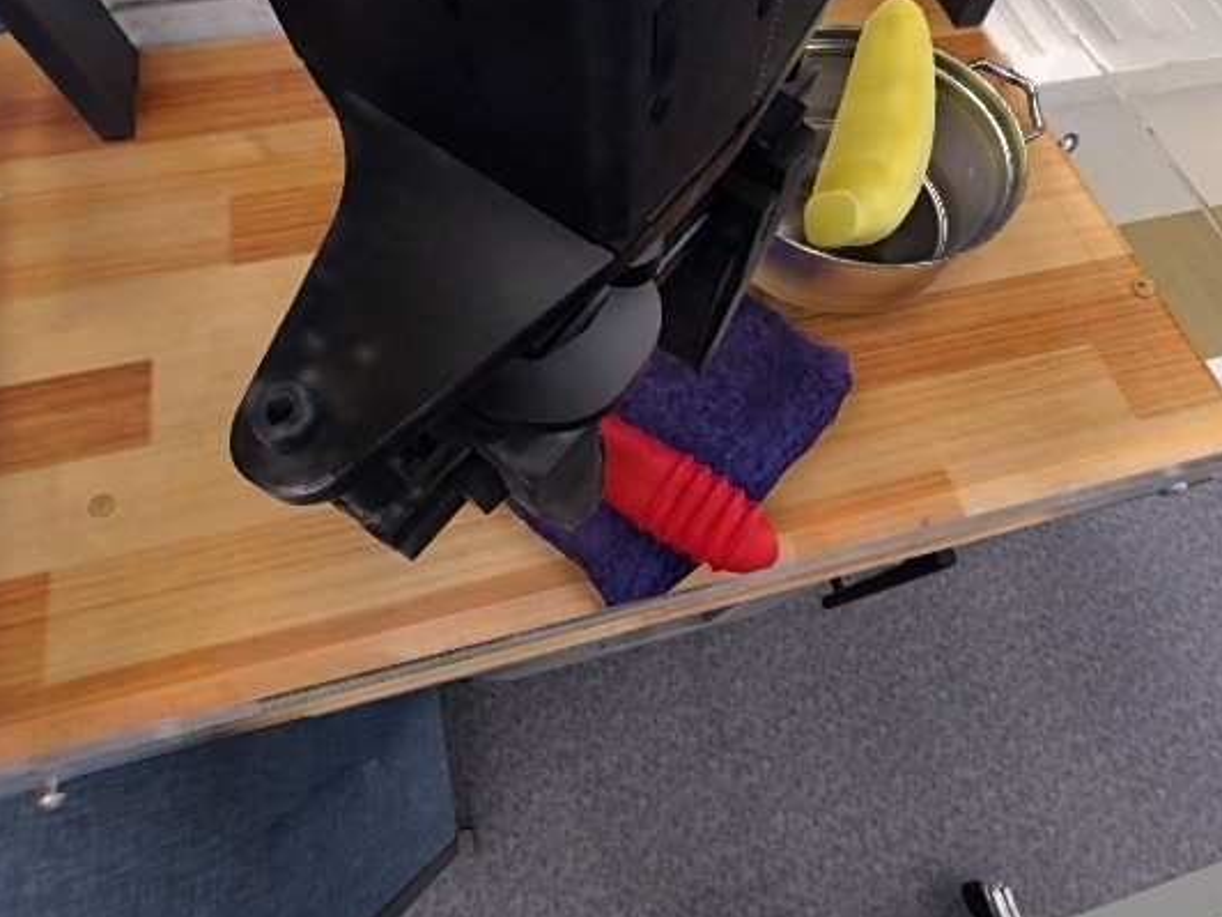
Question: Let's figure out how wide the banana is. Use metres.
Answer: 0.031 meters.

Question: Which is farther away in this picture, the banana or the fork?
Answer: The banana.

Question: How far is the fork seen at (690,492) from the banana seen at (871,118)? Use metres.
Answer: 0.132 meters.

